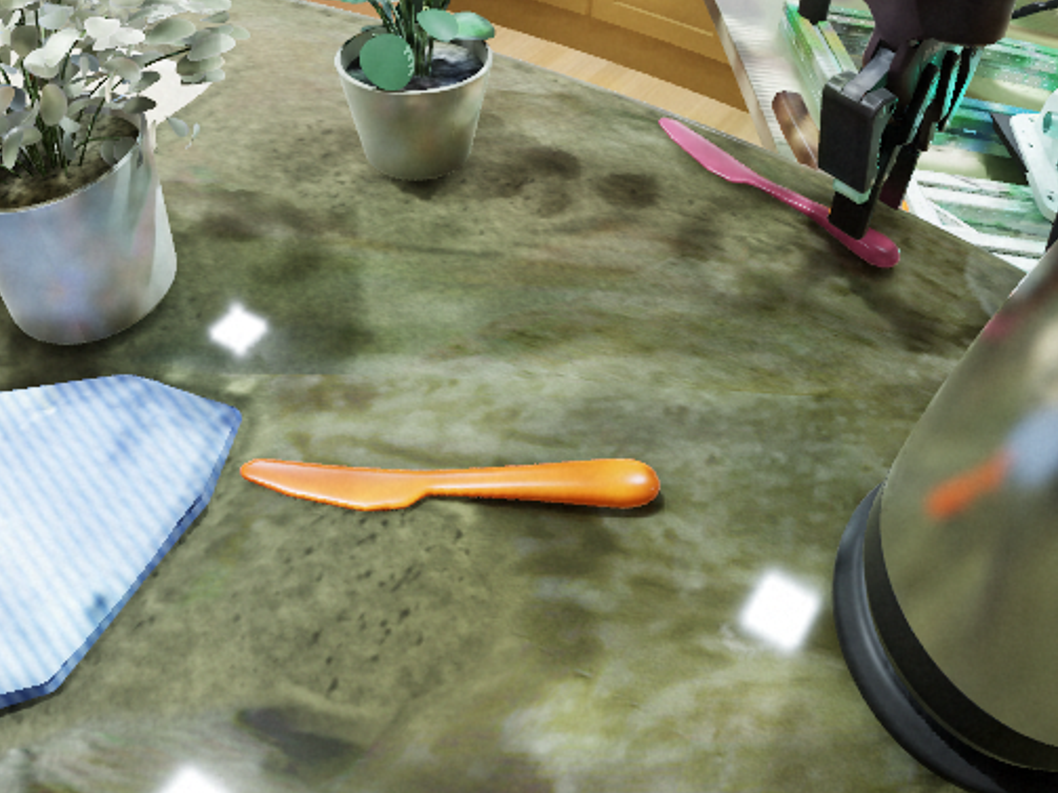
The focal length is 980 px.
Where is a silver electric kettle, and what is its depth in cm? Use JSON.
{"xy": [1027, 507], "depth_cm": 24.0}
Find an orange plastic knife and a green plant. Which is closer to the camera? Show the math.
Orange plastic knife: pixel (411, 486), depth: about 39.5 cm
Green plant: pixel (415, 97), depth: about 45.3 cm
Depths: 39.5 < 45.3
Answer: orange plastic knife
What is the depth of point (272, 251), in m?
0.49
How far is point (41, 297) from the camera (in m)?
0.42
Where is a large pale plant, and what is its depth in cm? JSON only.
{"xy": [114, 261], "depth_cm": 42.3}
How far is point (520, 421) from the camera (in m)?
0.42
